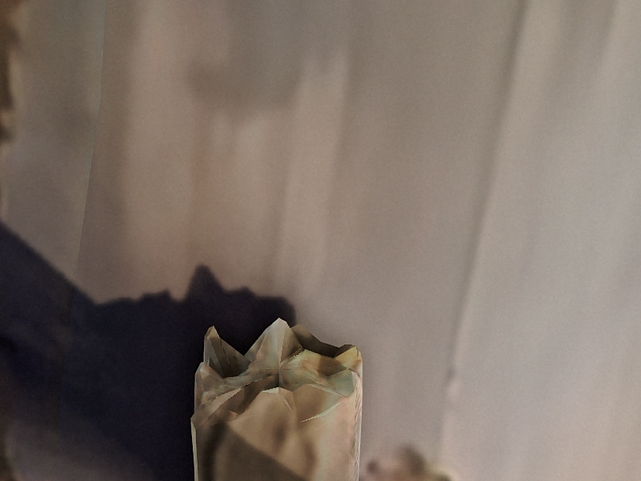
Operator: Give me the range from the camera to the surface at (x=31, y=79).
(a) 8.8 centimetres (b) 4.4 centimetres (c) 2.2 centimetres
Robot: (a) 8.8 centimetres
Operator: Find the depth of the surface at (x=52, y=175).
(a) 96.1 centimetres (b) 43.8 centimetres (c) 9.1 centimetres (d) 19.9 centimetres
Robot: (c) 9.1 centimetres
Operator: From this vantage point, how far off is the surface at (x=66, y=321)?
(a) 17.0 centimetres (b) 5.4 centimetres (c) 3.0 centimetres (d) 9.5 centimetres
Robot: (d) 9.5 centimetres
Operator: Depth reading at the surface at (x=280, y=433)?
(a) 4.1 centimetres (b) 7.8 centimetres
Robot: (b) 7.8 centimetres
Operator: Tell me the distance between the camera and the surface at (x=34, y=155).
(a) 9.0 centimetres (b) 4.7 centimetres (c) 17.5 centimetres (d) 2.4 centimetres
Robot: (a) 9.0 centimetres
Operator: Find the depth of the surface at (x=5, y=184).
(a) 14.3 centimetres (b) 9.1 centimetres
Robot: (b) 9.1 centimetres
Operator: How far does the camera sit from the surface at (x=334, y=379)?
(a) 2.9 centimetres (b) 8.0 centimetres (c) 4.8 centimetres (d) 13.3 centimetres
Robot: (b) 8.0 centimetres
